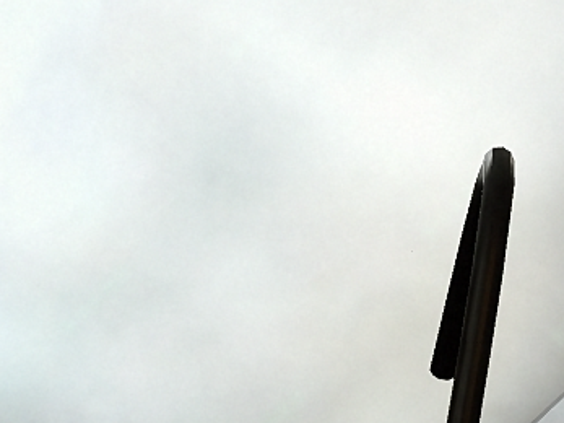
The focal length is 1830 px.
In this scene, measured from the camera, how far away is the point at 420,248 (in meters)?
1.339

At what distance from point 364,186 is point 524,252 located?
5.42 inches

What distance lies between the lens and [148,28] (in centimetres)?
122.1

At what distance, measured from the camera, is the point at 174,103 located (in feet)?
4.103

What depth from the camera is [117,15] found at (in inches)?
47.74

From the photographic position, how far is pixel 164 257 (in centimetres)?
130.8

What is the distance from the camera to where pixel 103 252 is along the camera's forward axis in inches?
51.11

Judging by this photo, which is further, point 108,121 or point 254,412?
point 254,412

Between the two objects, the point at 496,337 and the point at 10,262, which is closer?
the point at 10,262

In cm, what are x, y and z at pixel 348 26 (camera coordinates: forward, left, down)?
(124.4, -4.5, -12.5)

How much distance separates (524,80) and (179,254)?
0.272 metres

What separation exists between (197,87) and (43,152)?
0.115 m

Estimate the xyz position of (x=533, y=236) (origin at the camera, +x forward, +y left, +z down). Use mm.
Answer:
(1350, -184, 18)

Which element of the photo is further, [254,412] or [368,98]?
[254,412]

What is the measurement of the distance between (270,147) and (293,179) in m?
0.032

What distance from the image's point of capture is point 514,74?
4.208ft

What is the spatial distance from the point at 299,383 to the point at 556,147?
0.261 metres

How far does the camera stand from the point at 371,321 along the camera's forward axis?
4.473 ft

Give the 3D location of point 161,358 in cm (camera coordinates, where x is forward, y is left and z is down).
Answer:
(135.0, 8.9, 10.9)

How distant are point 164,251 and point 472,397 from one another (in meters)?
1.071

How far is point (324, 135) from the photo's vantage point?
4.205 ft
